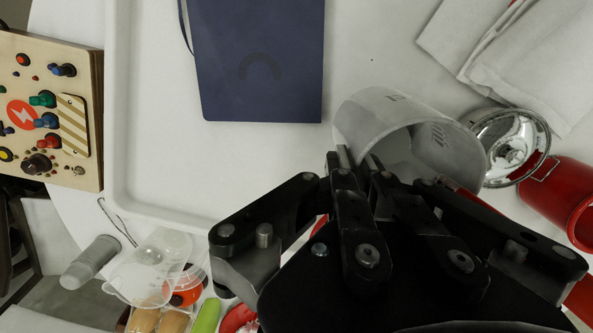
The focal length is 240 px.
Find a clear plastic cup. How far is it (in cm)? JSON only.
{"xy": [155, 288], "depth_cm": 35.2}
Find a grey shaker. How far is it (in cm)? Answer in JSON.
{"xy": [83, 262], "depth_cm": 35.2}
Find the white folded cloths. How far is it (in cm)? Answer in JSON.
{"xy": [487, 24], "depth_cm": 26.3}
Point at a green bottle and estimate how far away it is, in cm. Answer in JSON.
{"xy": [210, 312], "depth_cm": 41.3}
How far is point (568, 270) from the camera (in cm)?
7.6
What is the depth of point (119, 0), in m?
0.25
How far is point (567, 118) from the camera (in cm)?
27.0
